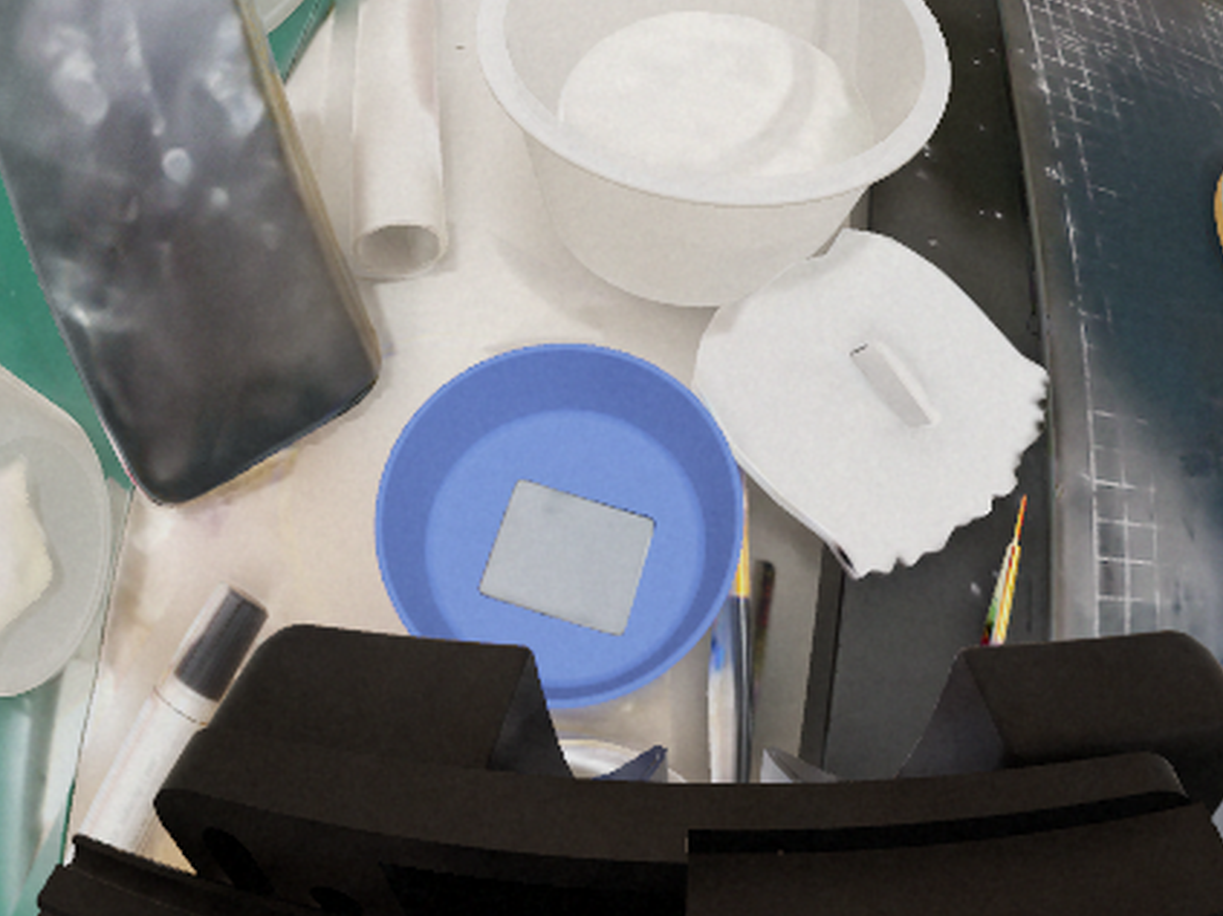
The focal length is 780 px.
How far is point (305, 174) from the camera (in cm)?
16.8
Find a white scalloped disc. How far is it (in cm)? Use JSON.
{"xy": [868, 417], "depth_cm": 18.3}
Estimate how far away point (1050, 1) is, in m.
0.269
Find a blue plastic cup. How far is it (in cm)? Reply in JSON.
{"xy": [461, 431], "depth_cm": 18.1}
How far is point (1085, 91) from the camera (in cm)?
24.9
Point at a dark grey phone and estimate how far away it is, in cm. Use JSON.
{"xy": [128, 85], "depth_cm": 13.7}
